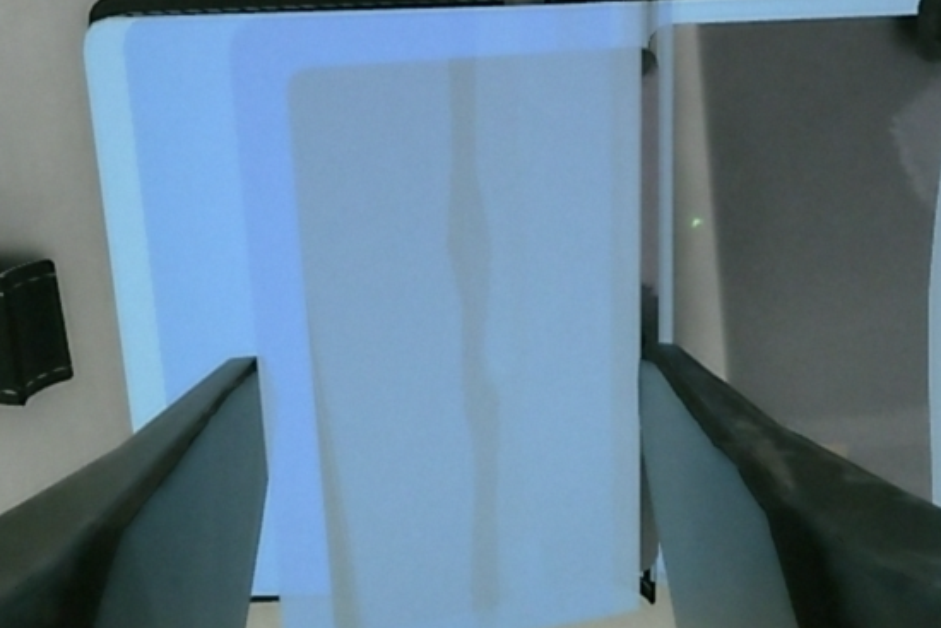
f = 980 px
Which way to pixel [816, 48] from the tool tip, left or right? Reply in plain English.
For pixel [816, 48], it's right.

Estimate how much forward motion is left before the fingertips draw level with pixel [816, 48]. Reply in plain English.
Around 0.032 meters to go.

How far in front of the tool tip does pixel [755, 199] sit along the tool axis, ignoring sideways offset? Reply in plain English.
Roughly 0.019 meters ahead of the tips.

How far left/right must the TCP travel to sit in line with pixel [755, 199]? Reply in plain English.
Close to 0.048 meters right.

